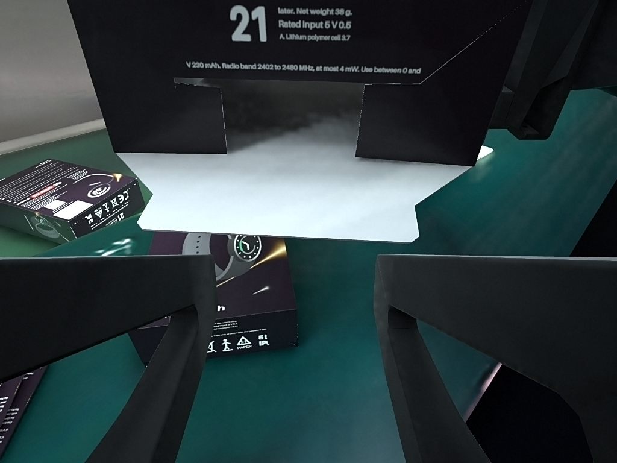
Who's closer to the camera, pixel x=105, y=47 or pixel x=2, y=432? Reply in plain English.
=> Of pixel x=105, y=47 and pixel x=2, y=432, the shallower in depth is pixel x=105, y=47.
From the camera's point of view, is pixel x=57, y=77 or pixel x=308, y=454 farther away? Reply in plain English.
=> Of the two, pixel x=308, y=454 and pixel x=57, y=77, the farther is pixel x=57, y=77.
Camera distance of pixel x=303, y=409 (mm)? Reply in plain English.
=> From the viewpoint of this photo, pixel x=303, y=409 is 212 mm away.
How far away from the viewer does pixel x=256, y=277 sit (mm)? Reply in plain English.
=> In this image, the depth of pixel x=256, y=277 is roughly 240 mm.
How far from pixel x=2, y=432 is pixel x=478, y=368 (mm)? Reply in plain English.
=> A string stretched from pixel x=478, y=368 to pixel x=2, y=432 would measure 286 mm.
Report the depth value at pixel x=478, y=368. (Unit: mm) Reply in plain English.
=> The distance from the camera to pixel x=478, y=368 is 234 mm.
